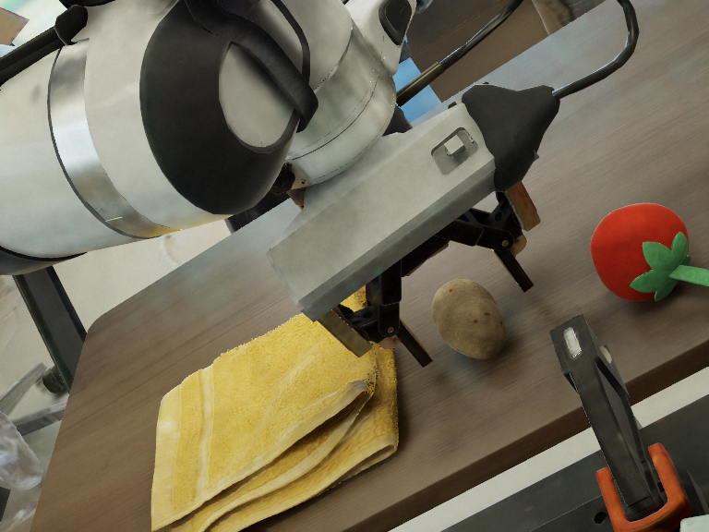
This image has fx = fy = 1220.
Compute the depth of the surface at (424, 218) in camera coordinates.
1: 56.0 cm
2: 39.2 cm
1
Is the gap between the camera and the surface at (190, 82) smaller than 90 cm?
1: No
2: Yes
2
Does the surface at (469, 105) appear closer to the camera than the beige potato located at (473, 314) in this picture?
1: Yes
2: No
1
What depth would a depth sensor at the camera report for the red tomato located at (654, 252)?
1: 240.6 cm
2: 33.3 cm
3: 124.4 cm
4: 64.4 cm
4
